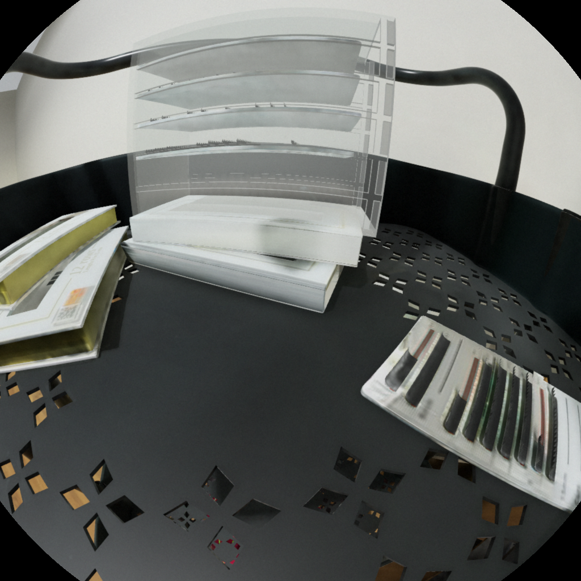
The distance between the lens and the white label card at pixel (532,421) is 4.3 cm.
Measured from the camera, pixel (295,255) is 10.2 cm away.
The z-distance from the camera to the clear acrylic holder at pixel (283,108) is 7.2 cm.
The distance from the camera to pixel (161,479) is 3.7 cm.
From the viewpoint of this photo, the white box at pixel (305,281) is 8.6 cm away.
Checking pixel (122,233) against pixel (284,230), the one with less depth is pixel (284,230).
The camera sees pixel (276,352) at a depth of 7.5 cm.
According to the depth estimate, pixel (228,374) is 6.5 cm from the camera.
